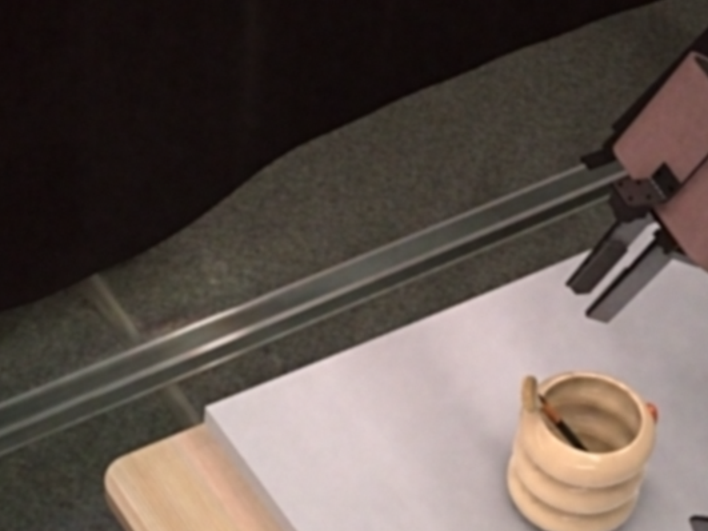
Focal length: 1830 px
<question>Is the spot at pixel (87, 0) less than 1 m away from where the picture was taken? True or false?</question>
<answer>False.</answer>
<question>What distance separates the spot at pixel (87, 0) from the spot at pixel (195, 203)? Report lengths in metres. Reply in plain English.</question>
<answer>The actual distance between the spot at pixel (87, 0) and the spot at pixel (195, 203) is close to 0.44 m.</answer>
<question>As seen in the photo, which lies farther from the camera: the spot at pixel (238, 367) or the spot at pixel (542, 298)? Reply in plain English.</question>
<answer>When the spot at pixel (238, 367) and the spot at pixel (542, 298) are compared by camera distance, the farther is the spot at pixel (238, 367).</answer>
<question>Depth check: which is nearer the camera, the spot at pixel (99, 32) or the spot at pixel (372, 244)? Reply in plain English.</question>
<answer>Depth-wise, of the spot at pixel (99, 32) and the spot at pixel (372, 244), the nearer is the spot at pixel (99, 32).</answer>
